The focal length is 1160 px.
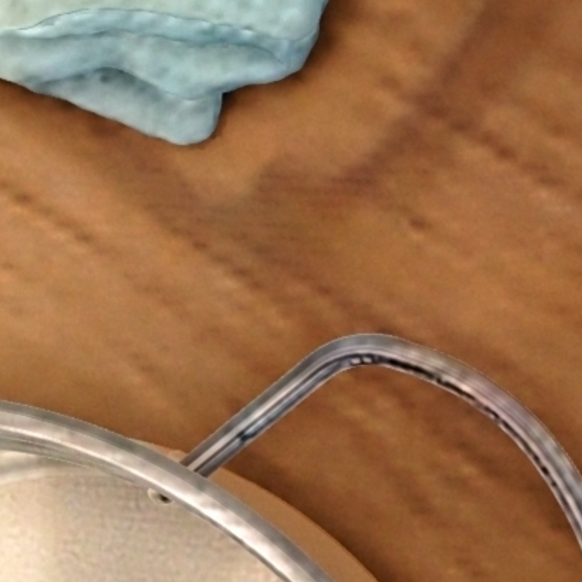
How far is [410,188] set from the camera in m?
0.116

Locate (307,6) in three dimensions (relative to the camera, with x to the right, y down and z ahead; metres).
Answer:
(0.002, -0.027, 0.112)

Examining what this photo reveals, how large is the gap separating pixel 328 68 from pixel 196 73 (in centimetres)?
1.3

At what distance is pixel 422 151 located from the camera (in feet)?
0.379

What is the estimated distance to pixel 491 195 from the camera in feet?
0.372

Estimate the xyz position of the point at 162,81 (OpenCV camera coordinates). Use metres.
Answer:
(-0.013, -0.021, 0.119)

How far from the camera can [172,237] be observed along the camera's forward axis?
0.402 feet

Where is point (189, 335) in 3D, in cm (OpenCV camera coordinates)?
(-1.1, 0.5, 12.2)

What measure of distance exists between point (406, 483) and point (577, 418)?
18 mm

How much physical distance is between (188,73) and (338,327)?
1.16 inches

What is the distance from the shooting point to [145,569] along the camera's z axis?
120mm

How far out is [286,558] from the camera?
0.085 meters

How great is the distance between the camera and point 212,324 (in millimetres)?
121

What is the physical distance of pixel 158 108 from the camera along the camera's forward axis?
0.121 m

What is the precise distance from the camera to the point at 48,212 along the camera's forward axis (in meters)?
0.127

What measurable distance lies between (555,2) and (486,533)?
2.06 inches

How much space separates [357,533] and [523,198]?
0.123 feet
